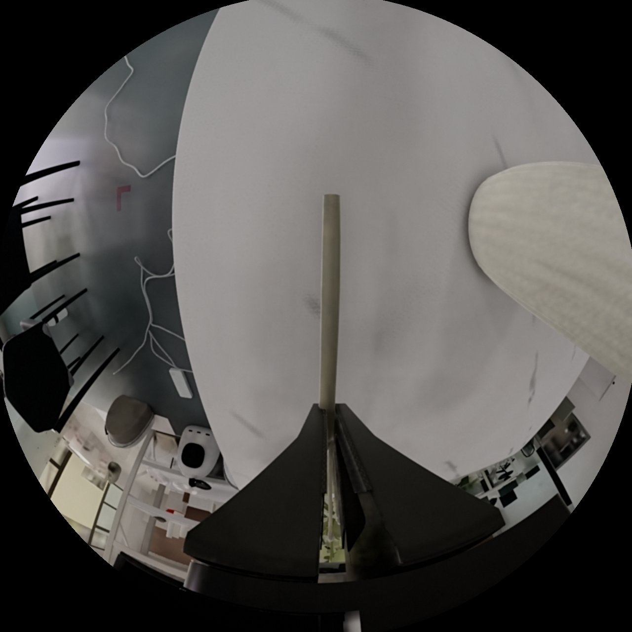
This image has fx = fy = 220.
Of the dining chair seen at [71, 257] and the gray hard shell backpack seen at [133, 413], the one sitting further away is the gray hard shell backpack.
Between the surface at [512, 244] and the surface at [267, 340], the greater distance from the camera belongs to the surface at [267, 340].
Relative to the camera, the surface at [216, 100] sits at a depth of 7.7cm.
